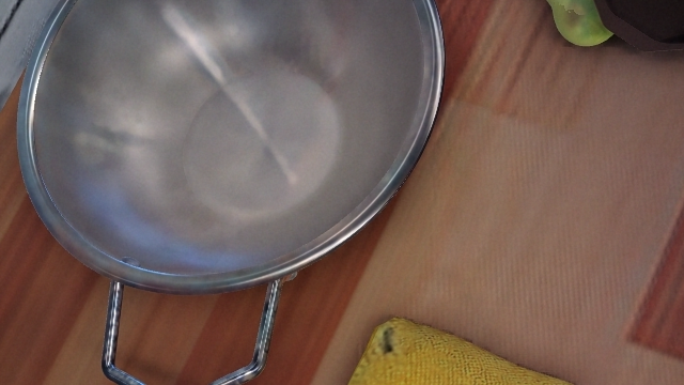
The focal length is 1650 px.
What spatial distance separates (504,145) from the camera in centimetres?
35.9

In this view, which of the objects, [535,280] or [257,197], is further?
[257,197]

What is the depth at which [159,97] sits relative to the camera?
0.386 meters

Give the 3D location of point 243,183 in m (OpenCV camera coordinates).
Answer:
(-0.022, -0.002, 0.373)

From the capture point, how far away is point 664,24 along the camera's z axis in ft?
1.068

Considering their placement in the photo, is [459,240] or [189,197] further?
[189,197]

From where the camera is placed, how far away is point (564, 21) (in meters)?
0.348

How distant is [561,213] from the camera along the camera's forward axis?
0.349 metres

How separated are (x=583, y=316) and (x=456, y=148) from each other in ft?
0.161

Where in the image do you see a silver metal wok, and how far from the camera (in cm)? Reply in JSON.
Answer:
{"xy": [203, 181], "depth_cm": 37.6}

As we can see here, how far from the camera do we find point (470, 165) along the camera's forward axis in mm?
360

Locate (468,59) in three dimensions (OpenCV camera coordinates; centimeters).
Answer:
(2.9, -3.0, 37.1)

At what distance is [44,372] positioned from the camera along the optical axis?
368 millimetres

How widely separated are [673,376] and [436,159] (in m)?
0.072

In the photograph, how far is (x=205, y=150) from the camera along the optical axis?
1.246 feet

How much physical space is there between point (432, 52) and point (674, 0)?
0.052 m
